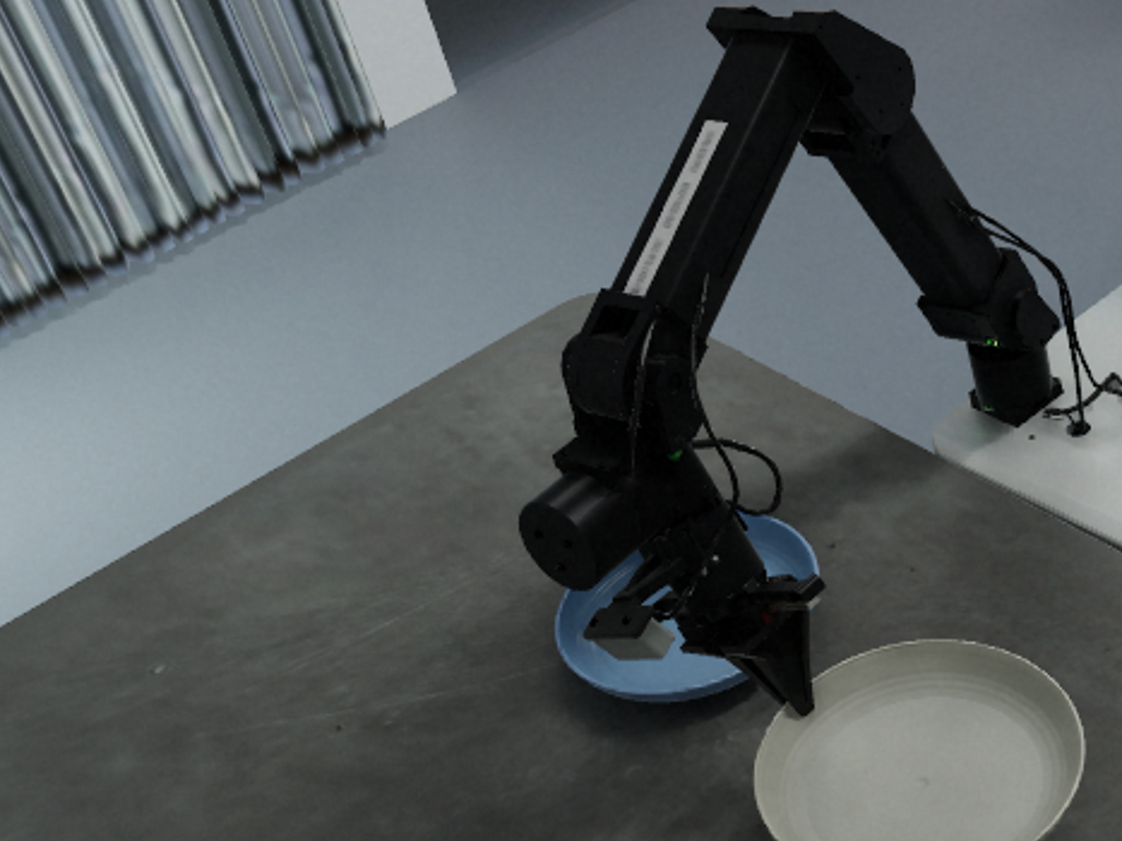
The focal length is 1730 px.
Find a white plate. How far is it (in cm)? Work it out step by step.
Location: (921, 743)
Opposite edges: (755, 767), (1082, 767)
Apparent size = 1082 - 755 = 327 px
Physical size ≈ 19.6 cm
Depth = focal length * physical size / apparent size = 1730 * 19.6 / 327 = 103.7 cm
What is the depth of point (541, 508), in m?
0.988
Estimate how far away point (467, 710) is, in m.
1.247
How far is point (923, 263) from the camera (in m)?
1.241
